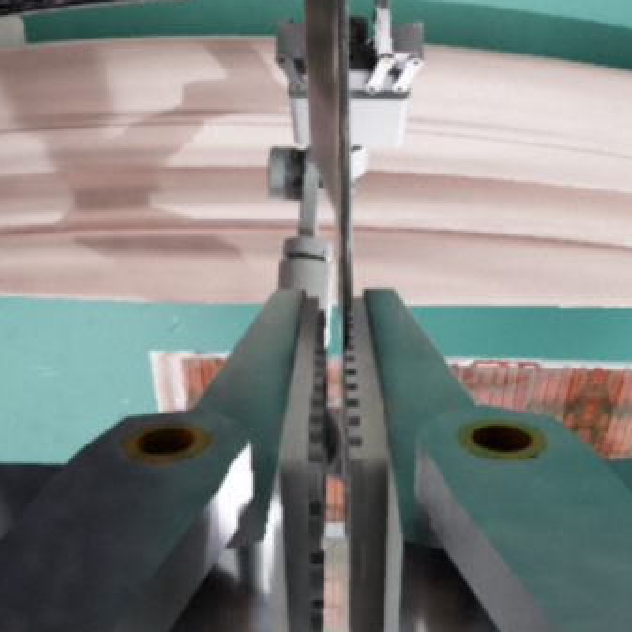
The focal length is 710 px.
### Work out how far pixel column 150, row 244 is from the camera's viewpoint.
Pixel column 150, row 244 appears at a camera distance of 95.2 cm.

### Which object lies further away from the lens, pixel column 32, row 402 or pixel column 40, row 149?
Of pixel column 32, row 402 and pixel column 40, row 149, the one sitting further away is pixel column 32, row 402.

### Camera-to-pixel column 126, row 342 range?
Pixel column 126, row 342 has a depth from the camera of 117.9 cm.

### Pixel column 165, row 87 and pixel column 42, row 218: which is further from the camera?
Of the pair pixel column 165, row 87 and pixel column 42, row 218, the one farther out is pixel column 42, row 218.

